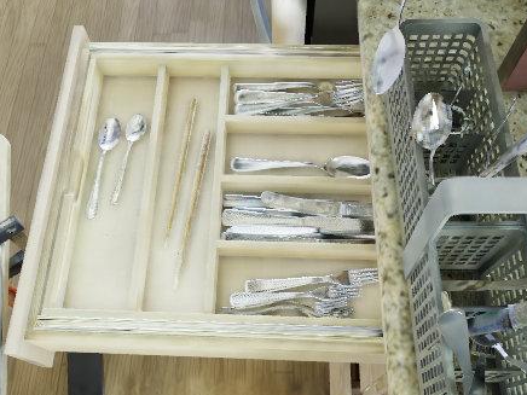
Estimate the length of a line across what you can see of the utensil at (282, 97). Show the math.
Actual size ≈ 12.1 cm
Endpoints: (234, 97), (313, 97)
Apparent size = 313 - 234 = 79 px
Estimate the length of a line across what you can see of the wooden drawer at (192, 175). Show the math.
Actual size ≈ 44.5 cm
Endpoints: (191, 43), (194, 356)
Apparent size = sqrt((194 - 191)^2 + (356 - 43)^2) = 313 px
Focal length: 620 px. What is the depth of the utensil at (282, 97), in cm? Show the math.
Distance = focal length * actual size / apparent size = 620 * 12.1 / 79 = 95.0 cm
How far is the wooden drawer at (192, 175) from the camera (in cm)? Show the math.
Distance = focal length * actual size / apparent size = 620 * 44.5 / 313 = 88.1 cm
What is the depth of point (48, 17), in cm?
206.6
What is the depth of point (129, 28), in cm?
203.0
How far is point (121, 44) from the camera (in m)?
0.960
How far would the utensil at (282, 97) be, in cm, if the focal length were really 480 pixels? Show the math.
Distance = focal length * actual size / apparent size = 480 * 12.1 / 79 = 73.5 cm
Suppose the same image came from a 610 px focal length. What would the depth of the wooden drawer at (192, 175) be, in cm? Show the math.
Distance = focal length * actual size / apparent size = 610 * 44.5 / 313 = 86.7 cm
